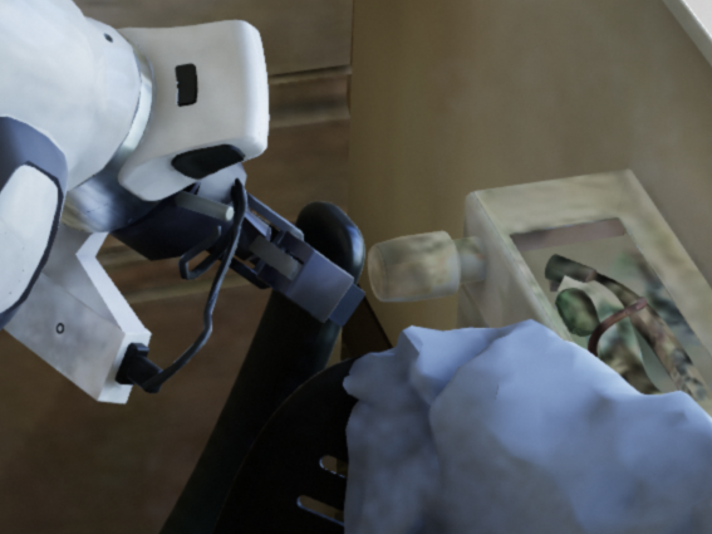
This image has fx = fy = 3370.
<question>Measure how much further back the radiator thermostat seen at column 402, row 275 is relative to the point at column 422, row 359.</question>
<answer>0.58 metres.</answer>
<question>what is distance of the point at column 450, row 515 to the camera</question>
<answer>1.60 metres.</answer>
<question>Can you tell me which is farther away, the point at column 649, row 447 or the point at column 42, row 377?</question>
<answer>The point at column 42, row 377.</answer>
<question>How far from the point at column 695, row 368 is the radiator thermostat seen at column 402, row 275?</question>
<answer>0.20 metres.</answer>
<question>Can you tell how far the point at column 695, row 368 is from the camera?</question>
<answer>2.17 metres.</answer>
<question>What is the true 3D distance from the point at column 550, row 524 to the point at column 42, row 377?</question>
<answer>1.12 metres.</answer>
